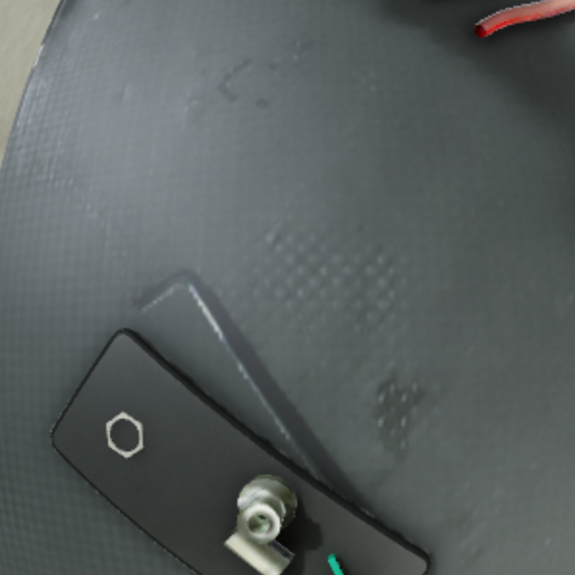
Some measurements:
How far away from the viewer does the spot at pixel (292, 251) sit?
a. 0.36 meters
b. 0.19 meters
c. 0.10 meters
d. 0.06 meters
b
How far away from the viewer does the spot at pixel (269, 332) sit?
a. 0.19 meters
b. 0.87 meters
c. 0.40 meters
a
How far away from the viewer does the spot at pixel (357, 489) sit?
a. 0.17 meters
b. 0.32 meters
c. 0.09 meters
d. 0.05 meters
a
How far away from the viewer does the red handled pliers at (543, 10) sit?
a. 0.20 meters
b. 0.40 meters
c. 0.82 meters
a
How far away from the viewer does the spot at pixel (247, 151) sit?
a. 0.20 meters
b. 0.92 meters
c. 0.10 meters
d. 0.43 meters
a
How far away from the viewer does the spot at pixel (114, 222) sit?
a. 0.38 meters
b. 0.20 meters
b
